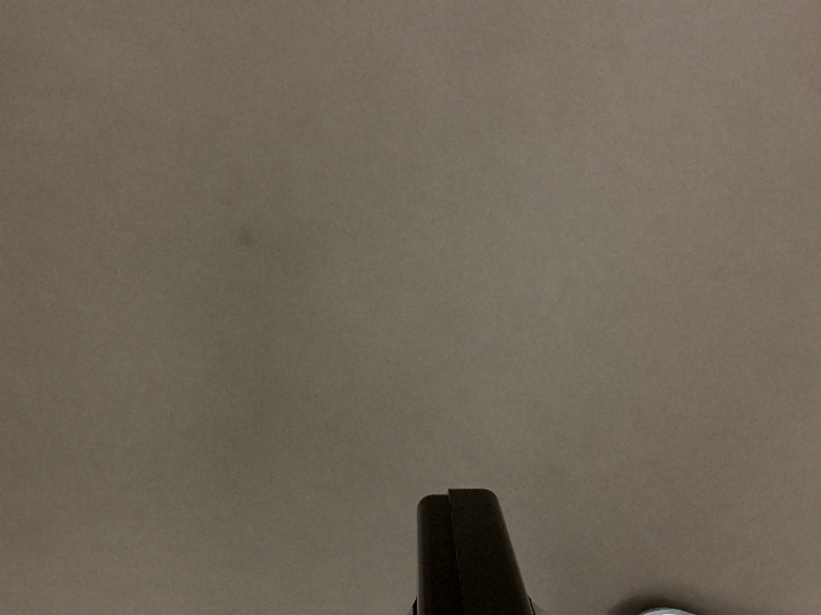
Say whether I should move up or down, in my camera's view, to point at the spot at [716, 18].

up

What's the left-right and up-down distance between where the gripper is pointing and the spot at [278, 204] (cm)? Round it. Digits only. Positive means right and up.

-5, 5

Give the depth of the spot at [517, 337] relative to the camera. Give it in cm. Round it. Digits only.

23

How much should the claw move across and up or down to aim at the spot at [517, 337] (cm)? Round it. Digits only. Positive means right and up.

3, 0

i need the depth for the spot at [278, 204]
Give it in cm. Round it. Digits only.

20

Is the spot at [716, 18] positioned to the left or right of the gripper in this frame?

right

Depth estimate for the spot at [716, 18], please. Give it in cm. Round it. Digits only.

18

